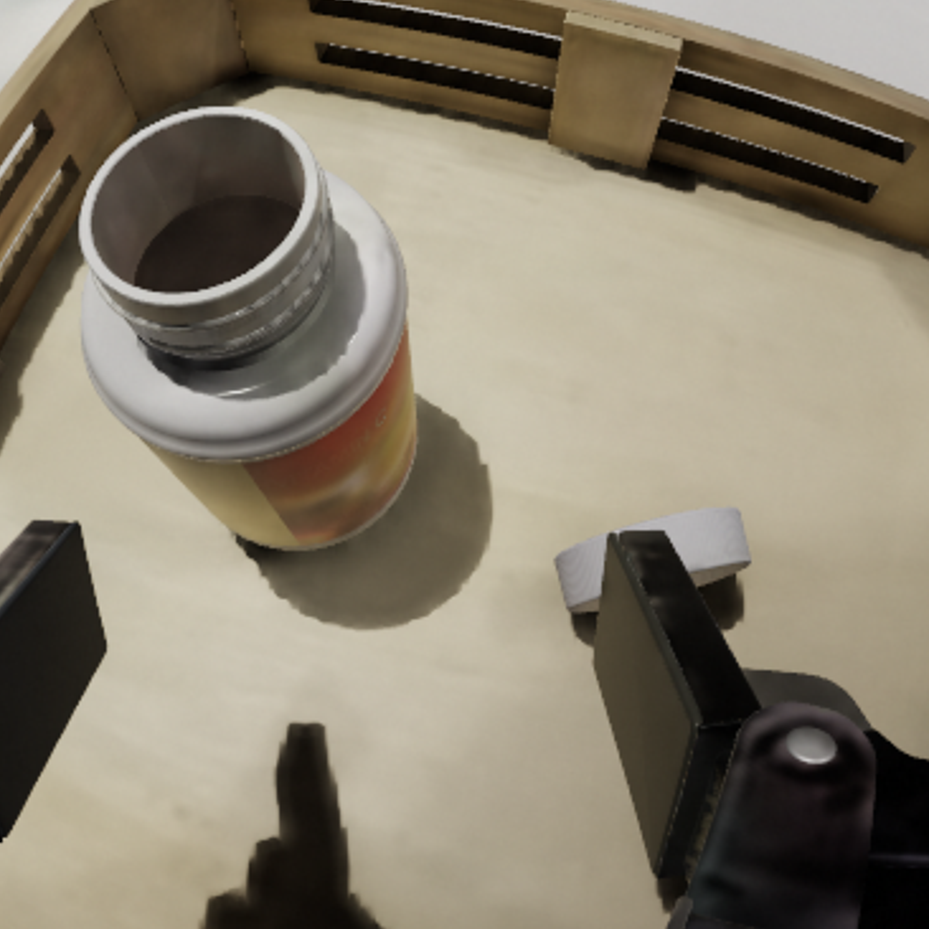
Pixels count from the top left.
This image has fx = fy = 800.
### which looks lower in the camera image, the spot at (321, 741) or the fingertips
the spot at (321, 741)

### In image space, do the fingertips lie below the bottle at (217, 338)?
yes

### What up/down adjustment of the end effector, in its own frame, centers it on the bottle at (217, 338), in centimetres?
2.9 cm up

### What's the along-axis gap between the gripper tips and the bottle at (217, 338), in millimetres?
11 mm

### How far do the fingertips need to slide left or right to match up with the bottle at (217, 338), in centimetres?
1.7 cm to the left

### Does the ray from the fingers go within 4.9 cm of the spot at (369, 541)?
yes

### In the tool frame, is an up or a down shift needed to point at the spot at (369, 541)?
down

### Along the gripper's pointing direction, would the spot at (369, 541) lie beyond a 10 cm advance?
no

